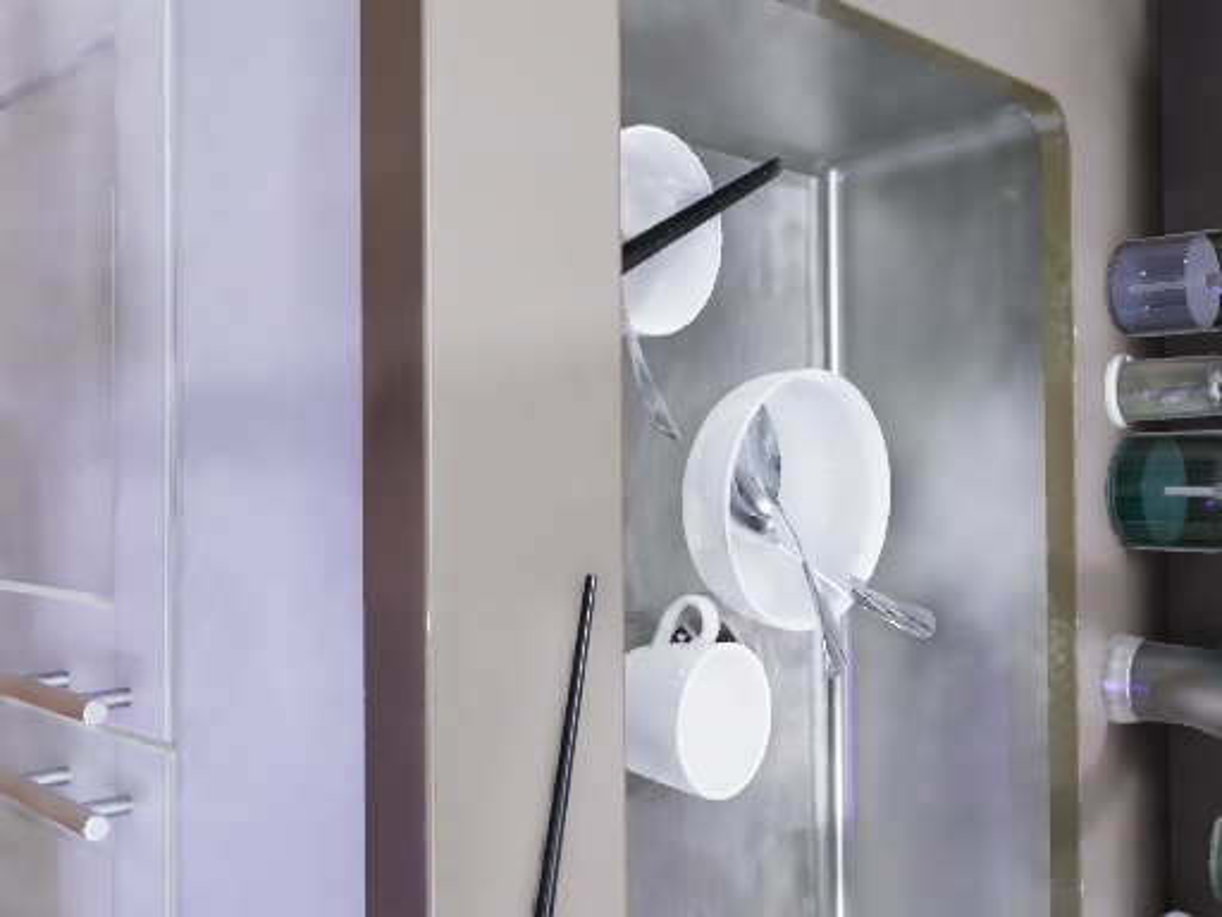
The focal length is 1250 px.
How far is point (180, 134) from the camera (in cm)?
58.0
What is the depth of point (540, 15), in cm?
46.6
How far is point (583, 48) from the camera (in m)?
0.481
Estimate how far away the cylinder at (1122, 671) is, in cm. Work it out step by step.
Physical span ≈ 5.5 cm
Endpoints: (1117, 722), (1127, 635)
Span in pixels = √((1127 - 1117)² + (722 - 635)²) = 88 px
Distance = focal length × physical span / span in pixels = 1250 × 5.5 / 88 = 78.1 cm
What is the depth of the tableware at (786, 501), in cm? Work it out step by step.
Physical span ≈ 16.2 cm
Endpoints: (786, 372), (786, 629)
Span in pixels = 629 - 372 = 257 px
Distance = focal length × physical span / span in pixels = 1250 × 16.2 / 257 = 78.8 cm
